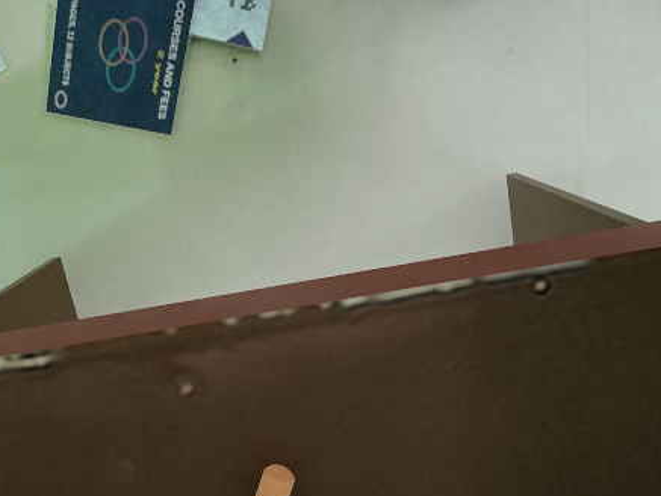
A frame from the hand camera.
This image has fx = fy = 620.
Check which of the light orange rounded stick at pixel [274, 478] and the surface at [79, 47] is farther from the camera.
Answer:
The surface at [79, 47].
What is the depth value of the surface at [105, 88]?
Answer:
1108 millimetres.
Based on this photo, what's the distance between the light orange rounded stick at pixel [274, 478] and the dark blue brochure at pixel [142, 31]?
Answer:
1105 millimetres.
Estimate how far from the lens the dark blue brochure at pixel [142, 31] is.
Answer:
1086 millimetres.
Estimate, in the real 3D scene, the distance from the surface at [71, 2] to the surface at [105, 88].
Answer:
158 millimetres.
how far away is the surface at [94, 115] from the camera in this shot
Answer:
1119 millimetres.
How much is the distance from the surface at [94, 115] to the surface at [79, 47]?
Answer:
122 millimetres.
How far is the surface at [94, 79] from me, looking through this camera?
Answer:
1104 millimetres.
